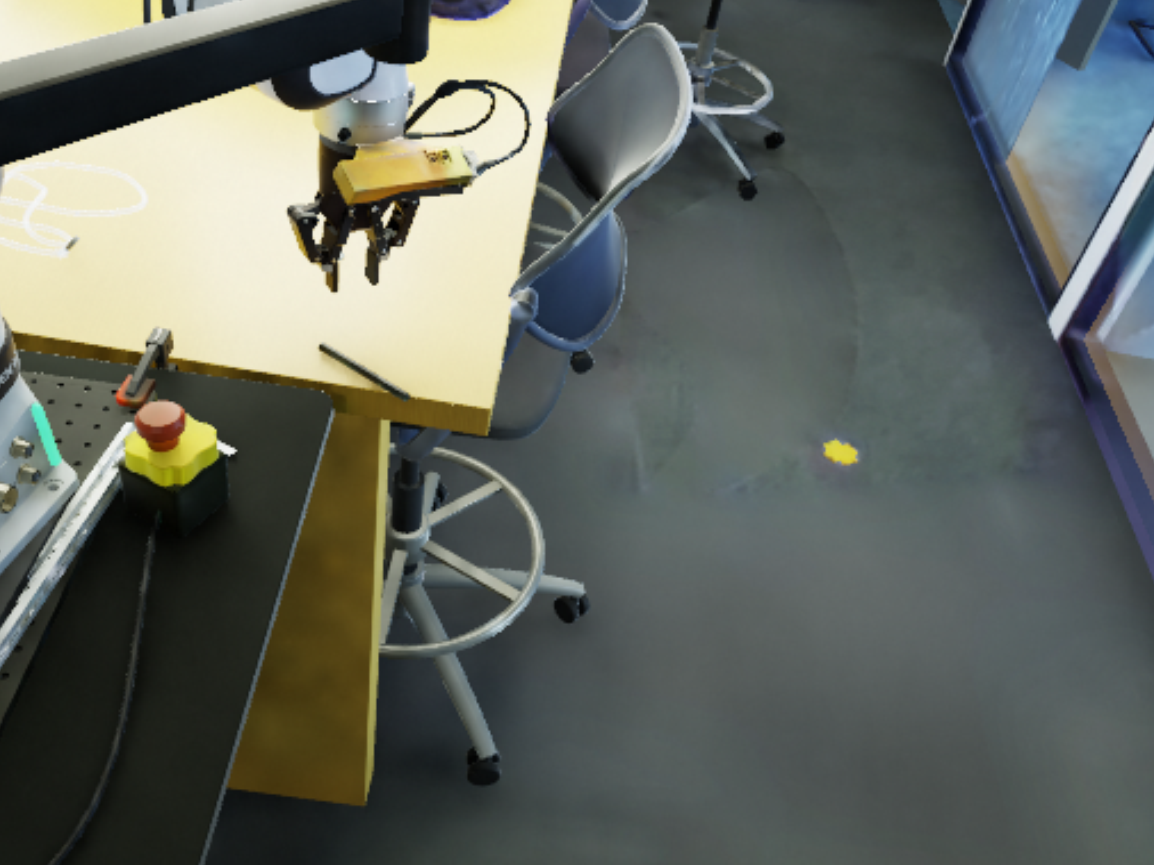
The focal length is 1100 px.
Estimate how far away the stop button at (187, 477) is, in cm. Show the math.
Real size ≈ 10.9 cm
Edge pixels: (123, 441), (227, 500)
Size in the image = √((227 - 123)² + (500 - 441)²) = 120 px
Depth = focal length × real size / size in the image = 1100 × 10.9 / 120 = 99.9 cm
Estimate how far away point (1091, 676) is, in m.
2.355
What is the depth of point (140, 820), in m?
0.783
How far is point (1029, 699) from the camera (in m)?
2.281
